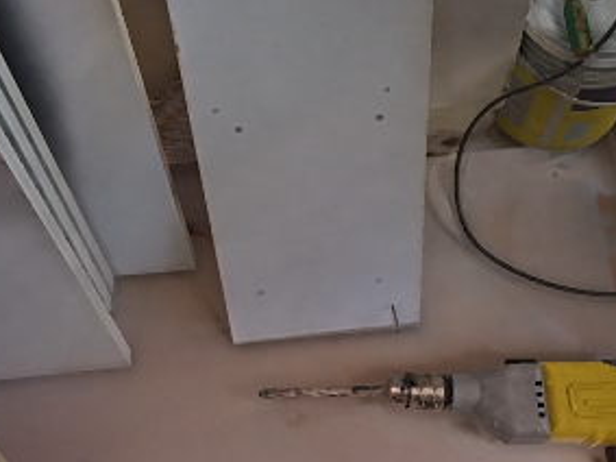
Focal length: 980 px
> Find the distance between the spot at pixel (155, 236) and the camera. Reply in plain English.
Roughly 109.0 cm from the viewpoint.
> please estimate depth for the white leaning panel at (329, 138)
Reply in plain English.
91.4 cm from the camera.
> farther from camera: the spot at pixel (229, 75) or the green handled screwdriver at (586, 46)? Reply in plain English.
The green handled screwdriver at (586, 46) is farther.
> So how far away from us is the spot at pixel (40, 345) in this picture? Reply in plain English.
Its depth is about 104.6 cm.
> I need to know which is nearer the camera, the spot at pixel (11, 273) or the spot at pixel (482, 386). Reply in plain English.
That's the spot at pixel (11, 273).
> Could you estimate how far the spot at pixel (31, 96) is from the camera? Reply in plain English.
About 83.0 cm.
